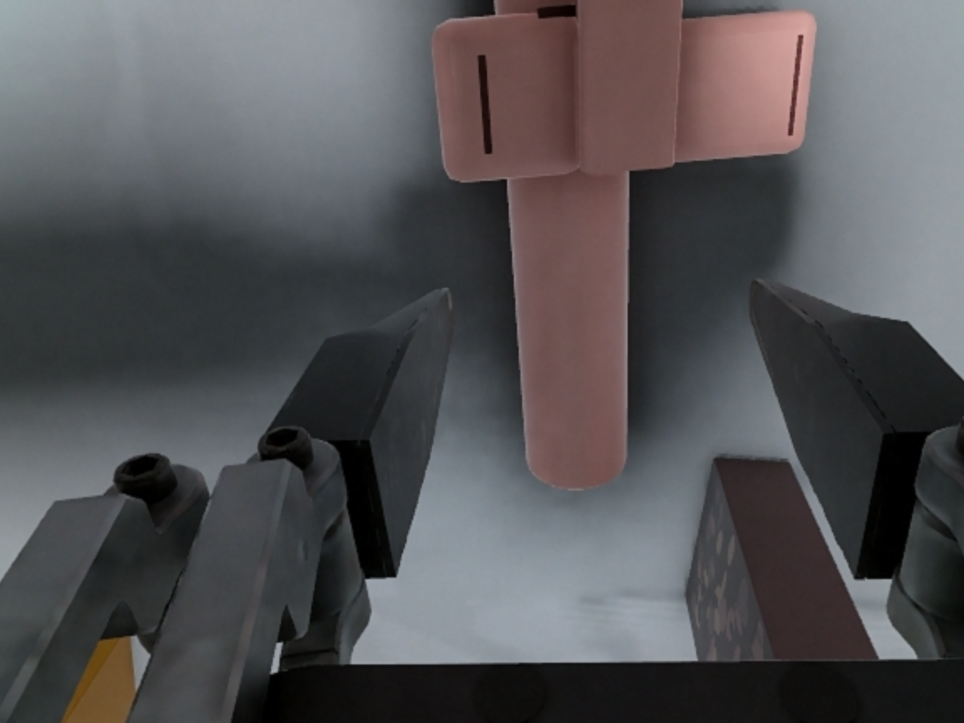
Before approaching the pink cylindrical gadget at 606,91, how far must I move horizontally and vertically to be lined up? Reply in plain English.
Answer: The alignment correction needed for the pink cylindrical gadget at 606,91 in the gripper's own frame is 0.000 m to the right and 0.034 m up.
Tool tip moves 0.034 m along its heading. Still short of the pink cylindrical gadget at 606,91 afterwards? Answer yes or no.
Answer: no
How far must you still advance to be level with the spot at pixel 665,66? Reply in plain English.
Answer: The remaining forward travel before the fingers are even with the spot at pixel 665,66 is 0.016 m.
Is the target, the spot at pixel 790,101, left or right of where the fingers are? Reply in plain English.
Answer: Aligning the TCP with the spot at pixel 790,101 requires a shift to the right.
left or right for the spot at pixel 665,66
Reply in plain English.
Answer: To center on the spot at pixel 665,66, the arm must translate right.
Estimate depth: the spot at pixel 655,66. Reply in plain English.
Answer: From the lens, the spot at pixel 655,66 is about 0.132 m away.
